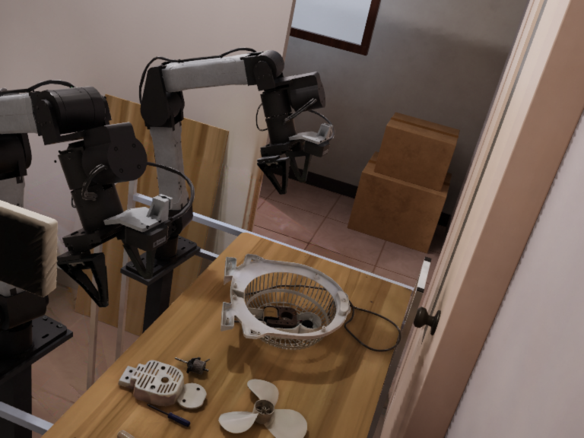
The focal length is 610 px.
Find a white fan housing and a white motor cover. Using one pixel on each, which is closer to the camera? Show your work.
White fan housing: at (239, 312), depth ≈ 122.0 cm
White motor cover: at (181, 390), depth ≈ 109.0 cm
Comparison: 109.0 < 122.0
Closer: white motor cover
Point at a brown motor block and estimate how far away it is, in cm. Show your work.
Location: (278, 312)
Edge pixels: (262, 315), (297, 318)
Size in pixels = √((297 - 262)² + (318 - 315)²) = 35 px
Actual size ≈ 7.5 cm
Depth = focal length · actual size / size in pixels = 610 · 7.5 / 35 = 130.7 cm
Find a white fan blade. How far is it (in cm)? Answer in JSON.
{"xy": [276, 417], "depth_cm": 107.8}
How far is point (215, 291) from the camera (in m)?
1.405
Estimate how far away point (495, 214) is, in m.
1.106
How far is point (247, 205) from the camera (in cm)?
237.3
